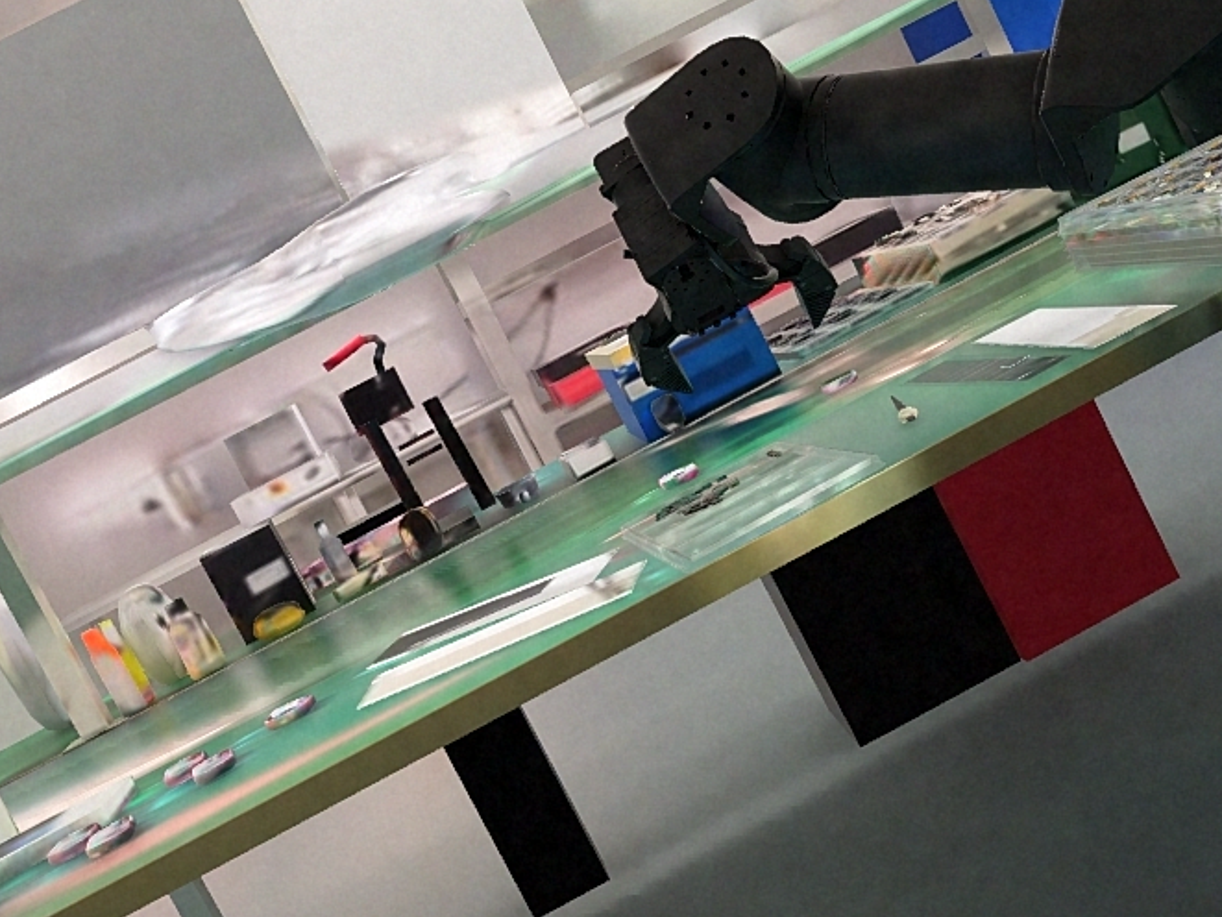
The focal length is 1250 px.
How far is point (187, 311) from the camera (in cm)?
129.9
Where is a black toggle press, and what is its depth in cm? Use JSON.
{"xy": [394, 398], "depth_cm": 185.5}
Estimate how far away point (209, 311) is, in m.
1.289
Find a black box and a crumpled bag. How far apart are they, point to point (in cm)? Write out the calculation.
Black box: at (232, 566), depth ≈ 185.9 cm
Crumpled bag: at (396, 224), depth ≈ 130.1 cm
Gap across the image ≈ 52.1 cm
Depth gap = 185.9 − 130.1 = 55.8 cm
Straight-line distance = √(gap across the image² + depth gap²) = √(52.1² + 55.8²) = 76.3 cm
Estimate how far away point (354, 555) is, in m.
2.064
